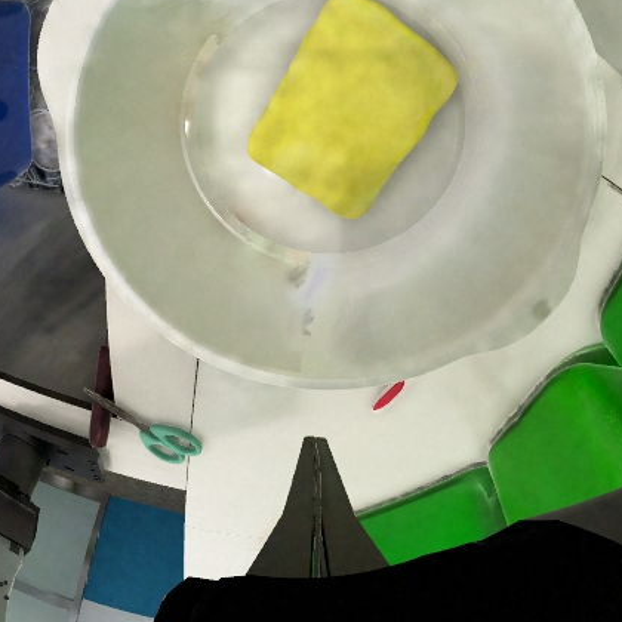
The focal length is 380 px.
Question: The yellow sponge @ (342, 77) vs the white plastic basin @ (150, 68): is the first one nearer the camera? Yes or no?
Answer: no

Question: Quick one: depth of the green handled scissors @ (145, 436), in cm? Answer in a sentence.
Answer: The green handled scissors @ (145, 436) lies at roughly 32.2 cm from the camera.

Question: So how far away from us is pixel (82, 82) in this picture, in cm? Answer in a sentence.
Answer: From the lens, pixel (82, 82) is about 9.1 cm away.

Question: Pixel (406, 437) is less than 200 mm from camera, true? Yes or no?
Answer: no

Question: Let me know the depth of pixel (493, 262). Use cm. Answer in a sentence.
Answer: Pixel (493, 262) is at a depth of 16.5 cm.

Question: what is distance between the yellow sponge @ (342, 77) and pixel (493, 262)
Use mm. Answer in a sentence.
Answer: In the real scene, the yellow sponge @ (342, 77) and pixel (493, 262) are separated by 111 mm, point to point.

